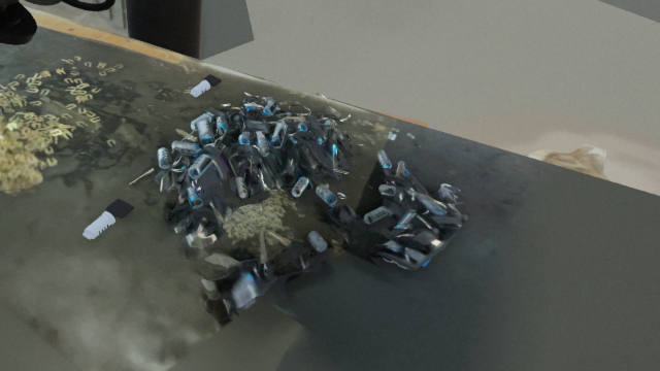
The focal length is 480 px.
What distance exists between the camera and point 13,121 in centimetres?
56.2

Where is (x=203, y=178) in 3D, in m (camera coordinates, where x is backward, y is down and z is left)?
(-0.530, -0.007, 0.140)

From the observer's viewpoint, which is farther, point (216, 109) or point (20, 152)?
point (216, 109)

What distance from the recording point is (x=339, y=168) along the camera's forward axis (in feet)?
2.046

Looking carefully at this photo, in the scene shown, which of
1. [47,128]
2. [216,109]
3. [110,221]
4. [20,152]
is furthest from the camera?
[216,109]

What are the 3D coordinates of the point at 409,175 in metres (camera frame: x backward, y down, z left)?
(-0.638, -0.013, -0.106)

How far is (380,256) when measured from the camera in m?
0.529

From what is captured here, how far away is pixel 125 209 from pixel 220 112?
0.680 feet

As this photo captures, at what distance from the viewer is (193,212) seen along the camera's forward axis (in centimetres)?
50.7

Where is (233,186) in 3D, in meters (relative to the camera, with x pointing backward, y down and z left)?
(-0.555, 0.001, 0.112)

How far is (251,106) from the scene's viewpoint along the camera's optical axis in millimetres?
635

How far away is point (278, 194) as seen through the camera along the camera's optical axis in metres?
0.571

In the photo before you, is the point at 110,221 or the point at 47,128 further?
the point at 47,128

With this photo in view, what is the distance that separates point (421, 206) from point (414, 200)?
1.3 cm

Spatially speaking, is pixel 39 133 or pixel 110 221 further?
pixel 39 133

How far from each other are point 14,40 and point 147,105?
0.319 metres

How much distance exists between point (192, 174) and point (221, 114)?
0.526 ft

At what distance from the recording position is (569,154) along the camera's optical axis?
1396 millimetres

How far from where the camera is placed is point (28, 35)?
13.12 inches

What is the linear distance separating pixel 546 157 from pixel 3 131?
1.210 m

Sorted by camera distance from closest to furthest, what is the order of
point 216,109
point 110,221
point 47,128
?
point 110,221 < point 47,128 < point 216,109

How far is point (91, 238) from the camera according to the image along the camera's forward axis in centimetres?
47.0

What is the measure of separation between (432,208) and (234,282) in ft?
0.852
